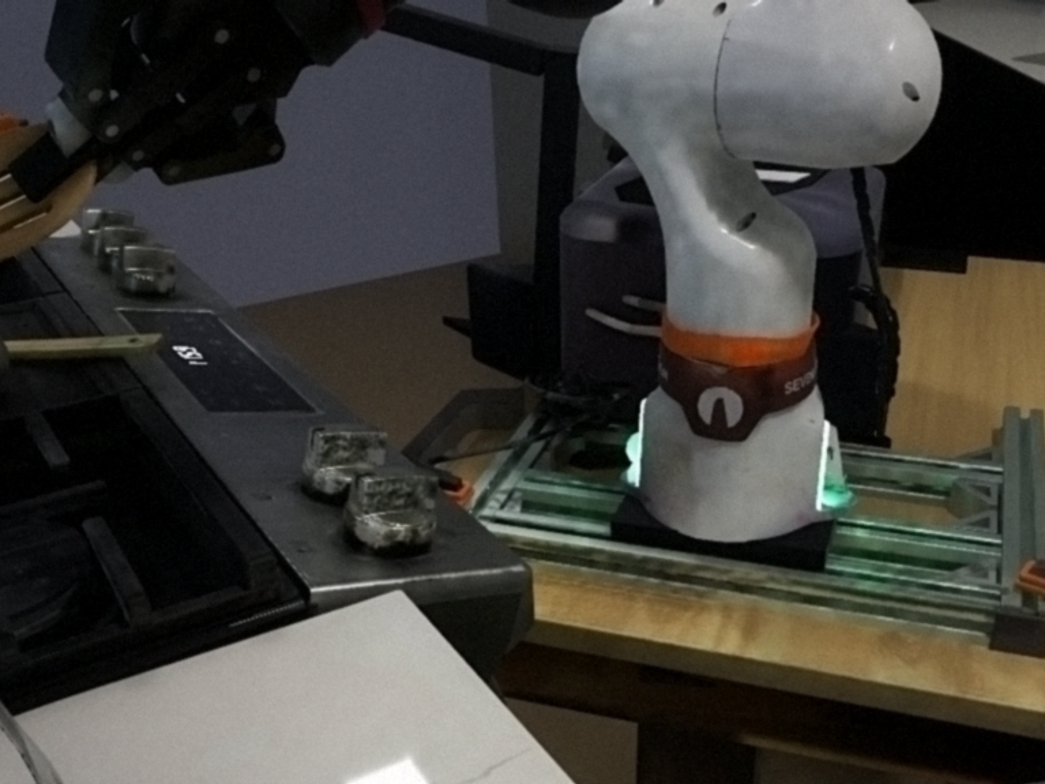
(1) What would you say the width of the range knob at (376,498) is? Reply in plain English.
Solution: Best guess: 52 millimetres.
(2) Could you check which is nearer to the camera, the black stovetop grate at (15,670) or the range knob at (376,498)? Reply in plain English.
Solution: Going with the black stovetop grate.
